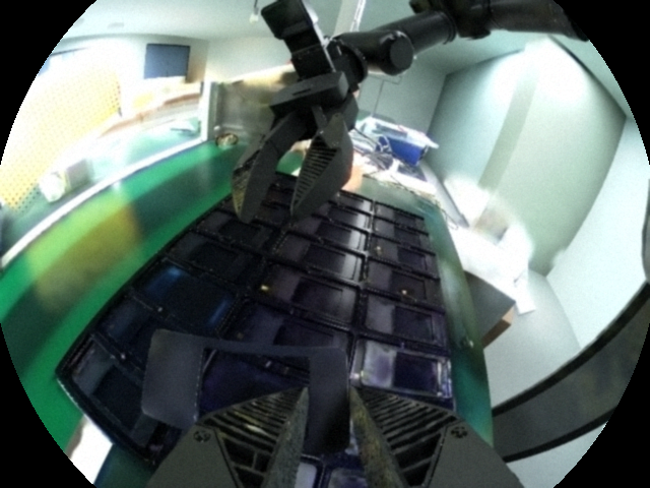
[request] Does the gap between the lens and the black tray grid @ (215, 314) exceed 20 inches?
[reply] no
[request] From where this photo was taken, how far away is the blue box @ (413, 144)?
[reply] 40.3 inches
[request] Depth-wise, which is further back, pixel (106, 273) or pixel (270, 372)?
[reply] pixel (106, 273)
[request] Please verify whether the lens is less than 4 inches from pixel (197, 286).
[reply] no
[request] Which of pixel (415, 283) and pixel (511, 284) is at the front, depth-wise?
[reply] pixel (415, 283)
[request] Say the depth of pixel (199, 210).
[reply] 15.5 inches
